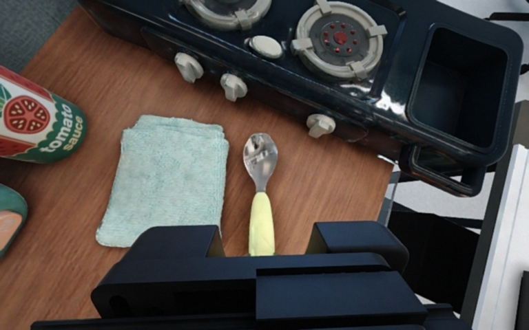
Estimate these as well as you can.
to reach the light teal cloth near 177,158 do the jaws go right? No.
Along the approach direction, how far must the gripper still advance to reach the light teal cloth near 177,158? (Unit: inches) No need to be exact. 2
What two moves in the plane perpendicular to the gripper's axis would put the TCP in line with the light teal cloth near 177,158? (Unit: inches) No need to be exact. left 3 and up 3
